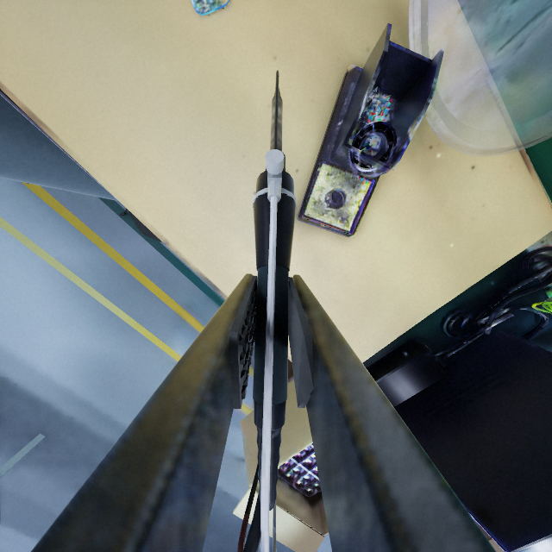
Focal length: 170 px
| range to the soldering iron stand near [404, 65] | 14.3 cm |
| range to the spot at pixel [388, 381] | 24.5 cm |
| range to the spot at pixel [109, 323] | 101.6 cm |
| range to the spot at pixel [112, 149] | 18.9 cm |
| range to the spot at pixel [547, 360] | 20.7 cm |
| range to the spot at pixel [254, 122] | 18.4 cm |
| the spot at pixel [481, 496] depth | 17.5 cm |
